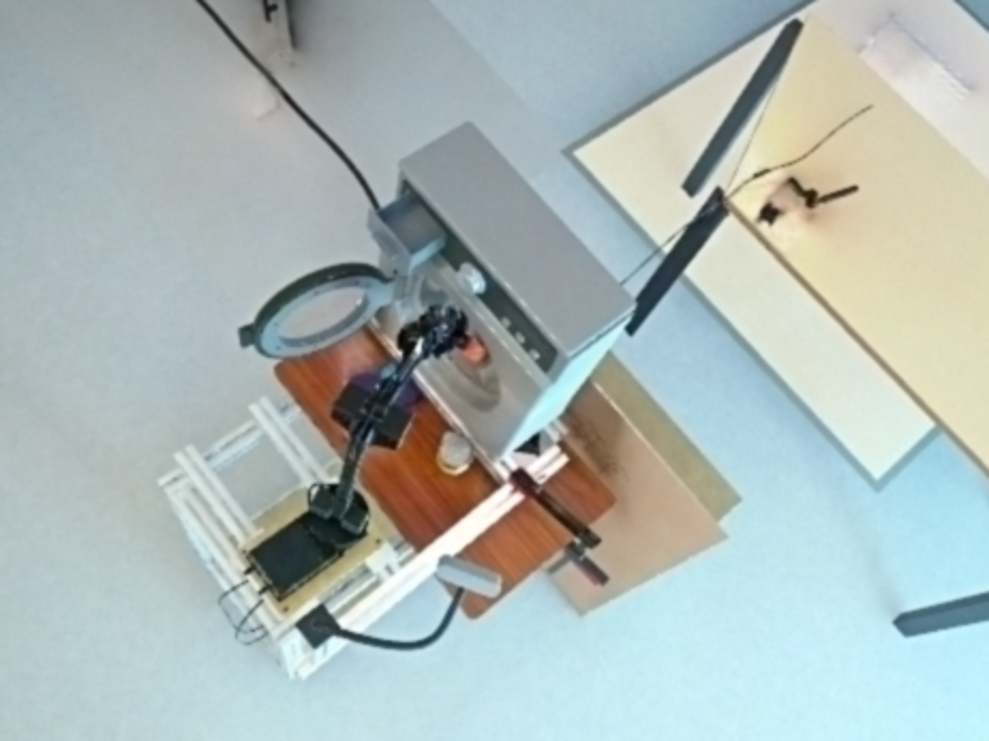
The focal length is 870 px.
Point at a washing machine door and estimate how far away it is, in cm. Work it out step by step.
Pixel: (341, 305)
Opposite edges: (242, 348), (387, 276)
Span in pixels = √((387 - 242)² + (348 - 276)²) = 162 px
True span ≈ 26.9 cm
Distance from the camera = focal length · true span / span in pixels = 870 · 26.9 / 162 = 144.5 cm
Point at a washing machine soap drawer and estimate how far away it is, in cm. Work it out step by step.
Pixel: (388, 228)
Opposite edges: (383, 205), (427, 257)
Span in pixels = √((427 - 383)² + (257 - 205)²) = 68 px
True span ≈ 10.1 cm
Distance from the camera = focal length · true span / span in pixels = 870 · 10.1 / 68 = 129.2 cm
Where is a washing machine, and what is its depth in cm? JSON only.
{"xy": [508, 232], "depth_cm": 126.4}
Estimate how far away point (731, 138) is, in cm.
260.2
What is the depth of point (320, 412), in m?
1.640
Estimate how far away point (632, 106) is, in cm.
297.2
